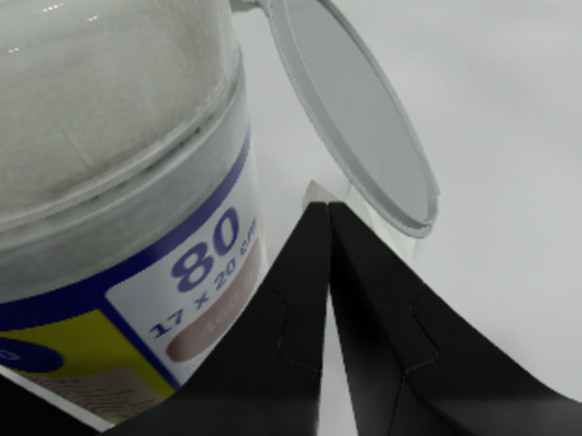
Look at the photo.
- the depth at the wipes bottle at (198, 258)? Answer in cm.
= 10.3
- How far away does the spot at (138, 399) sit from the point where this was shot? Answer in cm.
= 14.7
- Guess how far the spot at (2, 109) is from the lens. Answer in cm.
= 5.1
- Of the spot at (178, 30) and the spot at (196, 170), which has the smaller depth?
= spot at (178, 30)
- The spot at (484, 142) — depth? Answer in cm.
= 33.3
